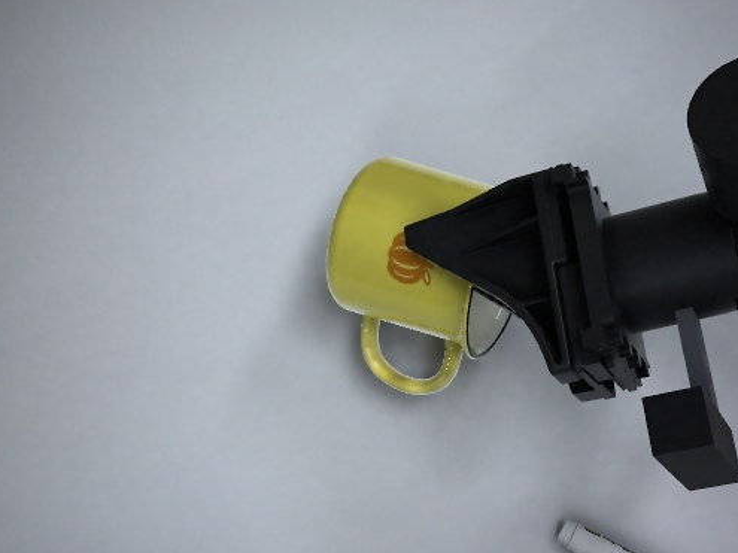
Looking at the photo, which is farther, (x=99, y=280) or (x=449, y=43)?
(x=449, y=43)

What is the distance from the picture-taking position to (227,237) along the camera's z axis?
73.8cm

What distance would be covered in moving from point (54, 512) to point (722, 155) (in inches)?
16.41

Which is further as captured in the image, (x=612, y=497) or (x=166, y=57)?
(x=166, y=57)

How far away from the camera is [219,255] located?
2.406ft

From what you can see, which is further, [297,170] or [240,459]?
[297,170]

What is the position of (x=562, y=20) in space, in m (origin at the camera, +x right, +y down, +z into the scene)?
(0.127, -0.168, 0.790)

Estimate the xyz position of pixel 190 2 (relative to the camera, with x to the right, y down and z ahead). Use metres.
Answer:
(-0.120, -0.184, 0.808)

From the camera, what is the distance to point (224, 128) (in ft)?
2.520

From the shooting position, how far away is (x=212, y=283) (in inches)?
28.58

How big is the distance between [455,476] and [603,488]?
0.082 meters

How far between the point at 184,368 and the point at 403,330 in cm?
13.1

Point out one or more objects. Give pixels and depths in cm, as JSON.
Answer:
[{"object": "whiteboard marker", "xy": [586, 541], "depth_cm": 64.1}, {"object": "yellow mug", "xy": [476, 322], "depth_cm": 67.1}]

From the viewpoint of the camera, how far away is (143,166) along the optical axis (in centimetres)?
76.0

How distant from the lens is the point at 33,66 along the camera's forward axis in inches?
31.22

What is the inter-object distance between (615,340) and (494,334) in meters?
0.143

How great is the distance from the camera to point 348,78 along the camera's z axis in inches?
30.67

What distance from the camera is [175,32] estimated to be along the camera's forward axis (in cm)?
79.9
